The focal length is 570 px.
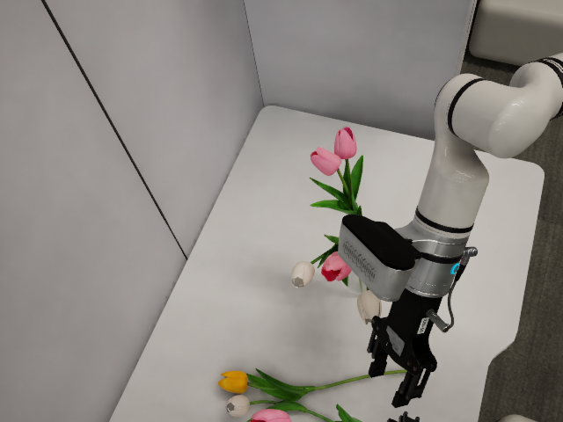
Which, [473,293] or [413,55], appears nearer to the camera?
[473,293]

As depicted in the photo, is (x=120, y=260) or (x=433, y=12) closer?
(x=120, y=260)

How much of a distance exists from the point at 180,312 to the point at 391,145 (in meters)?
0.546

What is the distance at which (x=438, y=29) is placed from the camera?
1.039m

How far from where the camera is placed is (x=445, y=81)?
1146 mm

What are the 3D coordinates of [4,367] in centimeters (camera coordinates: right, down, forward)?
(-33.0, 18.7, 68.2)

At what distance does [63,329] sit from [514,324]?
2.381 feet

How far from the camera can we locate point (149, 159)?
901 mm

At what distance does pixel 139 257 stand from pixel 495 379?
46.35 inches

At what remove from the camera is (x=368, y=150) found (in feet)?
3.926

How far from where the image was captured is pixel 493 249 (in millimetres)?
1056

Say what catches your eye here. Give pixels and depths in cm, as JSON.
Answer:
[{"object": "pink tulip", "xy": [343, 150], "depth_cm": 84.5}, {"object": "white tulip", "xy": [240, 406], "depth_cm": 90.5}, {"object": "orange-yellow tulip", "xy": [230, 384], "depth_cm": 94.0}]

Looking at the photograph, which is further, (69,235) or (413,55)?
(413,55)

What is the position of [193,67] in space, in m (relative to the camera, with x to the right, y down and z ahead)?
(-0.147, -0.240, 0.954)

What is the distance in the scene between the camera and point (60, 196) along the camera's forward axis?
2.326ft

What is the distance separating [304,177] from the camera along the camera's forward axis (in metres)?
1.178

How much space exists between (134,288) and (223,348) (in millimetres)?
191

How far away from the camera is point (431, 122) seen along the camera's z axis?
126.0cm
